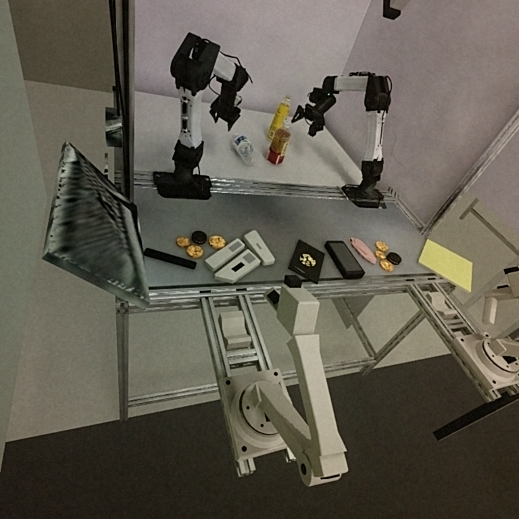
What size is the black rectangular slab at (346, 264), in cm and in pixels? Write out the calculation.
Real size ≈ 16.0 cm
Endpoints: (331, 240), (356, 278)
Apparent size = √((356 - 331)² + (278 - 240)²) = 45 px
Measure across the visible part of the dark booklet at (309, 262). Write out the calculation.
Real size ≈ 10.1 cm
Endpoints: (293, 253), (321, 269)
Apparent size = √((321 - 293)² + (269 - 253)²) = 32 px
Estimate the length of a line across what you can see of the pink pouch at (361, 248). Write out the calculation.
Real size ≈ 12.8 cm
Endpoints: (351, 237), (375, 262)
Apparent size = √((375 - 351)² + (262 - 237)²) = 35 px
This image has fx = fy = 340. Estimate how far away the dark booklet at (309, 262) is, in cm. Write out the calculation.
Depth = focal length · real size / apparent size = 340 · 10.1 / 32 = 107.3 cm
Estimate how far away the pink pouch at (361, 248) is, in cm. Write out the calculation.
Depth = focal length · real size / apparent size = 340 · 12.8 / 35 = 124.3 cm
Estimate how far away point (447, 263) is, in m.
1.277
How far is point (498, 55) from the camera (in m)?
1.145
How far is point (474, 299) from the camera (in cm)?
207.2
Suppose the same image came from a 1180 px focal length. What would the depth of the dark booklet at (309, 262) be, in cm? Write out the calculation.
Depth = focal length · real size / apparent size = 1180 · 10.1 / 32 = 372.4 cm
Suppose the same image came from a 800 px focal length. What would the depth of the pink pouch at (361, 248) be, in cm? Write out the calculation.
Depth = focal length · real size / apparent size = 800 · 12.8 / 35 = 292.6 cm
